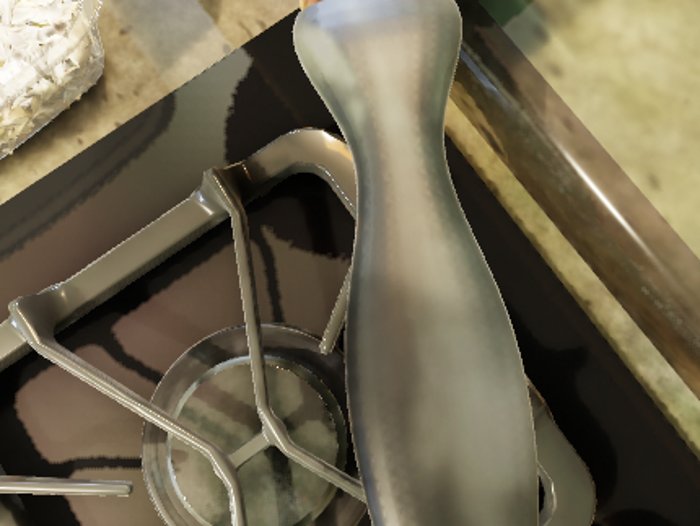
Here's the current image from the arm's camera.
(1) distance camera the clear food container at <28, 100>
Report lengths in metres. A rough figure will do.
Solution: Roughly 0.34 meters.
(2) distance camera the frying pan at <386, 100>
Report lengths in metres. A rough figure will do.
Solution: Roughly 0.15 meters.
(3) distance camera point <238, 20>
Report lengths in metres. A rough figure will do.
Solution: Roughly 0.39 meters.
(4) distance camera point <645, 54>
Report lengths in metres. A rough figure will do.
Solution: Roughly 0.20 meters.
(5) distance camera point <691, 274>
Report lengths in metres. A rough figure will do.
Solution: Roughly 0.19 meters.
(6) distance camera point <342, 354>
Report lengths in metres. A rough figure will do.
Solution: Roughly 0.35 meters.
(7) At what distance from the camera does point <551, 329> appear (metres)? A rough figure will do.
Solution: Roughly 0.35 meters.
(8) depth from camera for point <56, 354>
Report lengths in metres. A rough figure will do.
Solution: Roughly 0.30 meters.
